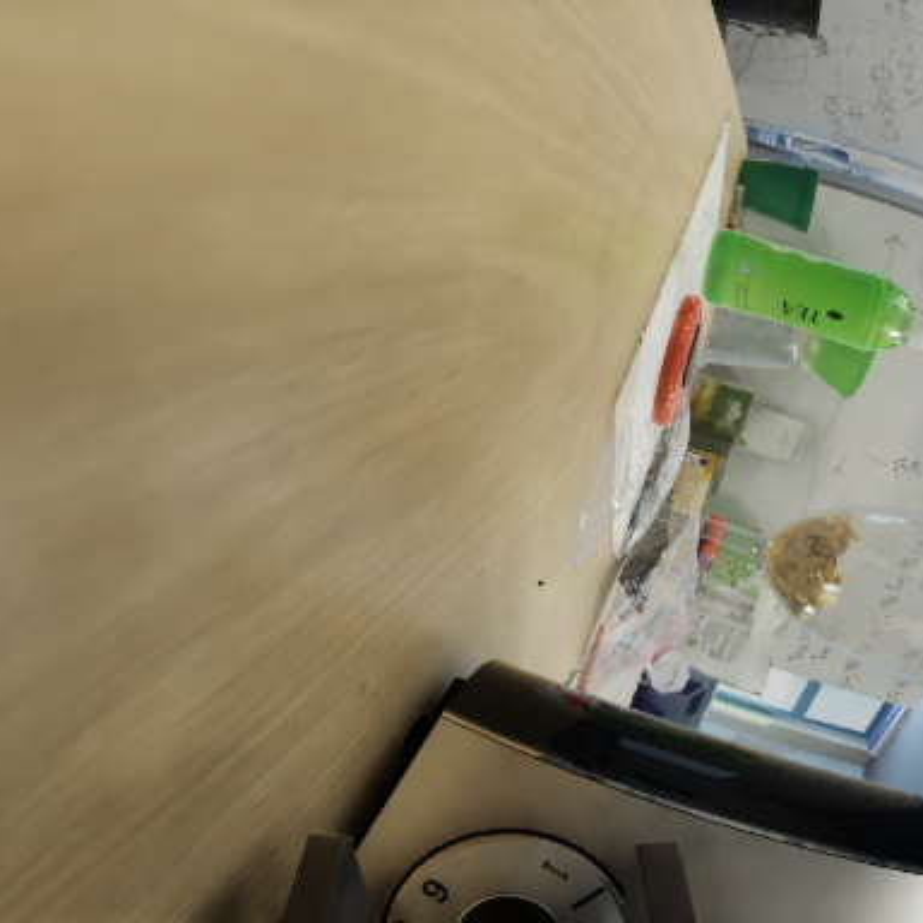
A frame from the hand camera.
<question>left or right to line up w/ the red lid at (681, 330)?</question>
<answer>right</answer>
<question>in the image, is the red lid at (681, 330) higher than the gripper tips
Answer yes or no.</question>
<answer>yes</answer>
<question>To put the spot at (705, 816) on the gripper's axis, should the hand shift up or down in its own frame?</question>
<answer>down</answer>
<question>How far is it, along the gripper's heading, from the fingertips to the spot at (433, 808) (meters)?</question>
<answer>0.025 meters</answer>
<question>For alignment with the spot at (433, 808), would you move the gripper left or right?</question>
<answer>left</answer>
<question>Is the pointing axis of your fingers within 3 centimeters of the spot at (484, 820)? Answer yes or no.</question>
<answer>yes</answer>
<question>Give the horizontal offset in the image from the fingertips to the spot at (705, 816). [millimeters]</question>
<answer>right: 45 millimeters</answer>
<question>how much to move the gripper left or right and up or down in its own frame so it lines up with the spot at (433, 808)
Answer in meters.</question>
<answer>left: 0.014 meters; down: 0.014 meters</answer>
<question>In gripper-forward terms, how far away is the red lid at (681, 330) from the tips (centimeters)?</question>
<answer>29.9 centimeters</answer>
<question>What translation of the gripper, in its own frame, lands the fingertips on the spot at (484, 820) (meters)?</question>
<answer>left: 0.003 meters; down: 0.014 meters; forward: 0.023 meters</answer>
